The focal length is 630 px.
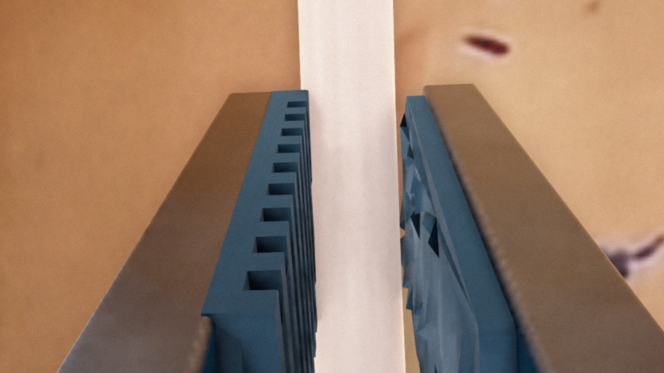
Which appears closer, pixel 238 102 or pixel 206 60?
pixel 238 102

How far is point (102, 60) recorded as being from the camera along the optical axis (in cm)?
11.1

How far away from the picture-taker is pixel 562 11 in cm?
10.9

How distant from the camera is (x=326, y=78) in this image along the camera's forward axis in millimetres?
68

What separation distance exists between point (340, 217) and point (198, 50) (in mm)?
56

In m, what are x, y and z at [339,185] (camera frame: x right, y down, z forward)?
(0.001, 0.000, 0.068)

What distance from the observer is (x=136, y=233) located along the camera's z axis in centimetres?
11.4

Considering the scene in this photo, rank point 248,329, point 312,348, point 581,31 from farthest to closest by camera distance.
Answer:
point 581,31
point 312,348
point 248,329

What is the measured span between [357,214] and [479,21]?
2.23 inches

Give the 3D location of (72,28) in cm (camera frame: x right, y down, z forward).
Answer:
(-4.6, -2.8, 11.1)

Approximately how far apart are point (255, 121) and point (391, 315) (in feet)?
0.09

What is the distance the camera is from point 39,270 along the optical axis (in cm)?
11.5

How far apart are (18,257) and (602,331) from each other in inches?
4.31

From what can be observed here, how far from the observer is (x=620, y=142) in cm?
11.1

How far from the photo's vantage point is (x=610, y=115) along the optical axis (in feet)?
0.36

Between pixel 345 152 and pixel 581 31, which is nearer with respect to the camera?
pixel 345 152

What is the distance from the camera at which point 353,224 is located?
2.70 inches

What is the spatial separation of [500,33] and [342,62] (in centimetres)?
5.3

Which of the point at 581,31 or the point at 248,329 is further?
the point at 581,31

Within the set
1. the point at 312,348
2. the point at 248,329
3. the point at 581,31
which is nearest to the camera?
the point at 248,329

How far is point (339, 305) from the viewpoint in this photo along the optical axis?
0.07 m

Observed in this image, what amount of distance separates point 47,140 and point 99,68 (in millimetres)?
16

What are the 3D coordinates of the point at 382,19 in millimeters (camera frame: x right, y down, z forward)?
(5, -18, 68)
